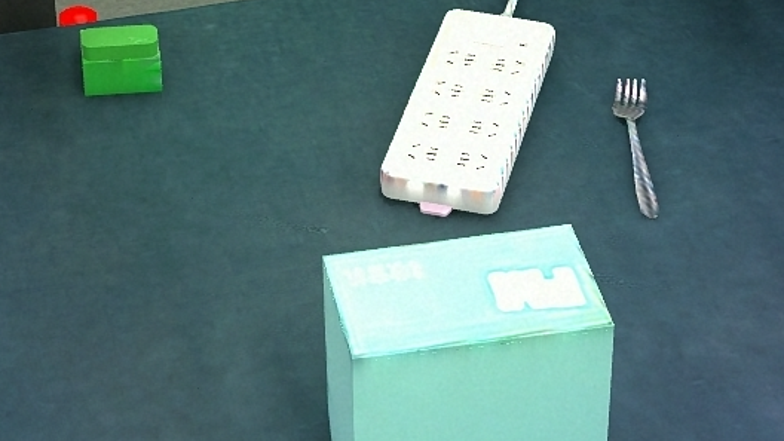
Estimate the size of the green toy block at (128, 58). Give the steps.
Real span ≈ 6.4 cm
Edges: (81, 62), (160, 57)
Span in the image = √((160 − 81)² + (62 − 57)²) = 79 px
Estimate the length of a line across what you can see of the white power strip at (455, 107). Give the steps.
Real span ≈ 9.9 cm
Edges: (412, 92), (523, 132)
Span in the image = √((523 − 412)² + (132 − 92)²) = 118 px
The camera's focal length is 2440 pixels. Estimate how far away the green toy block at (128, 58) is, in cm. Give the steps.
Depth = focal length × real span ÷ span in the image = 2440 × 6.4 ÷ 79 = 197.7 cm
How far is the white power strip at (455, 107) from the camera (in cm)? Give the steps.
Depth = focal length × real span ÷ span in the image = 2440 × 9.9 ÷ 118 = 204.7 cm
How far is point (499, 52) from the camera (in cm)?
201.0
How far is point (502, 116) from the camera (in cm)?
194.2
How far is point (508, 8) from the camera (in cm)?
208.3
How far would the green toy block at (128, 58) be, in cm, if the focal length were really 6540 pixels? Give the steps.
Depth = focal length × real span ÷ span in the image = 6540 × 6.4 ÷ 79 = 529.8 cm
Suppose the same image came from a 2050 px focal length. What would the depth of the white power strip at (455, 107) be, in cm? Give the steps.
Depth = focal length × real span ÷ span in the image = 2050 × 9.9 ÷ 118 = 172.0 cm
